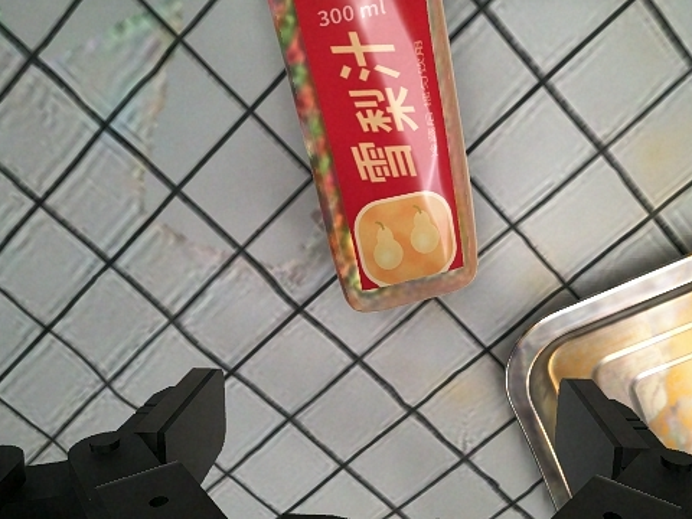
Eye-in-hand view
Distance between end-effector fingertips and the bottle at (364, 166)?
9 centimetres
Which way should you move, and how far in each direction, so you point directly at the point at (659, 98)?
right: 11 centimetres, then up: 9 centimetres
how much do we shift the wrist sideways to center the fingers on the point at (659, 206)
right: 11 centimetres
What is the depth gap between the gripper fingertips and the point at (659, 206), along the approach direction only?
11 centimetres
